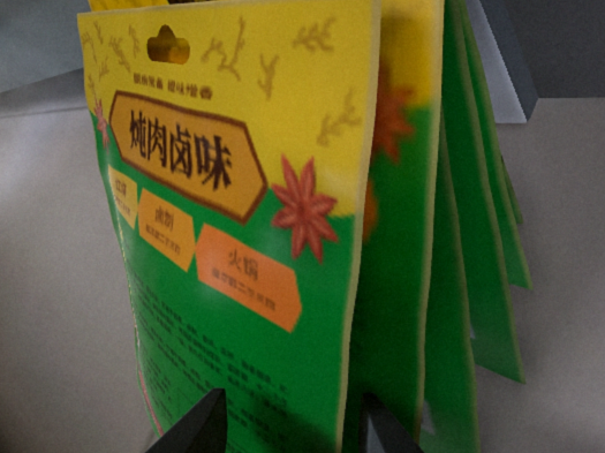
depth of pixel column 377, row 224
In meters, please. 0.087
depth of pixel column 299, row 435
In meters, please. 0.101
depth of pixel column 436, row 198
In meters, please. 0.091
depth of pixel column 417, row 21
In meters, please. 0.065
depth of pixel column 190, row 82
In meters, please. 0.102
